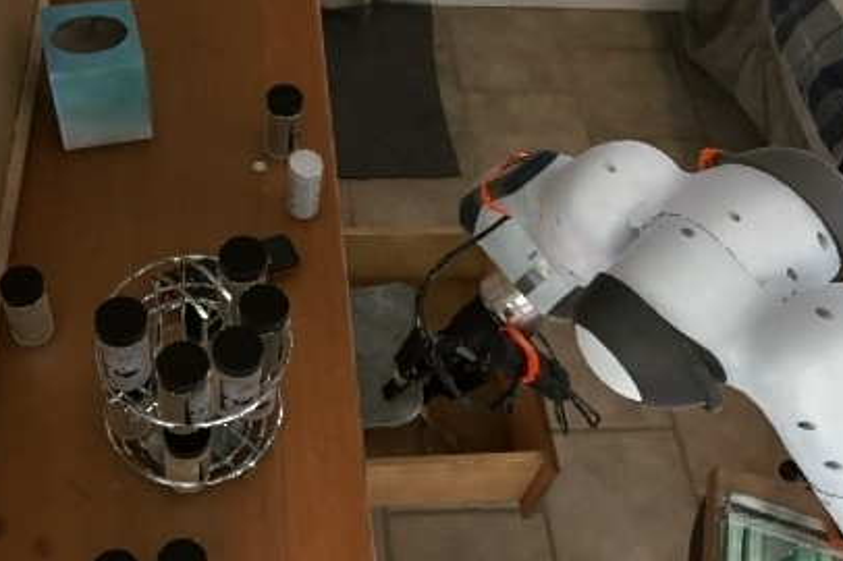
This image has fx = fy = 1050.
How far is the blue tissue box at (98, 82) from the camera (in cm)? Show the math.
True size ~ 16.9 cm
Endpoints: (86, 2), (108, 142)
Size in pixels = sqrt((108 - 86)**2 + (142 - 2)**2) = 142 px
Depth = focal length * true size / size in pixels = 1050 * 16.9 / 142 = 125.0 cm
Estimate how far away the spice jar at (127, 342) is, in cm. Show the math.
True size ~ 4.2 cm
Endpoints: (97, 344), (149, 341)
Size in pixels = sqrt((149 - 97)**2 + (344 - 341)**2) = 52 px
Depth = focal length * true size / size in pixels = 1050 * 4.2 / 52 = 84.8 cm
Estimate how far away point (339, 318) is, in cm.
117.4
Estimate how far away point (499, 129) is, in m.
2.572
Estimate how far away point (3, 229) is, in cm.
116.6
